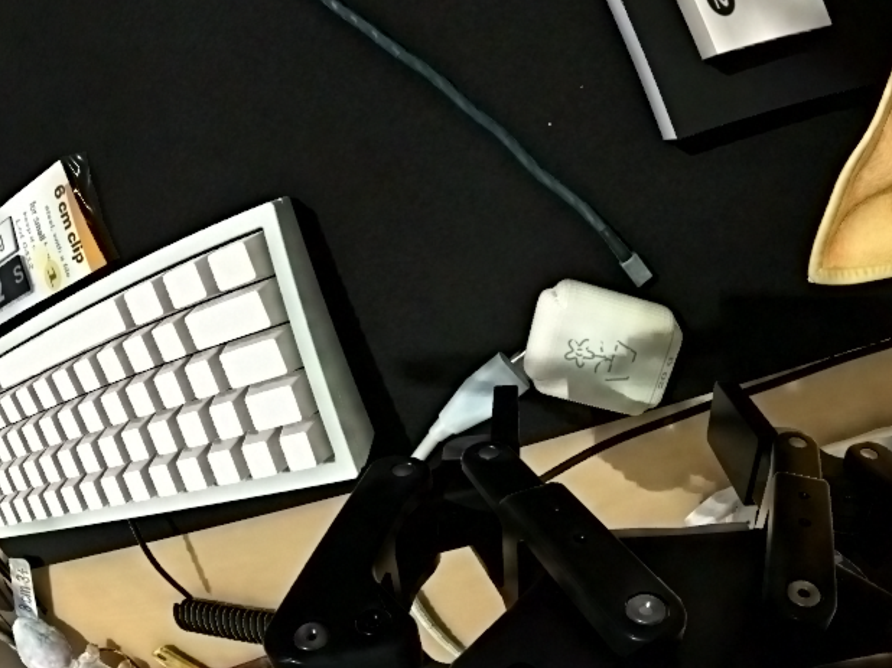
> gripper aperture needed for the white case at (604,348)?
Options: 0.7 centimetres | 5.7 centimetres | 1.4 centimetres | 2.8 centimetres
5.7 centimetres
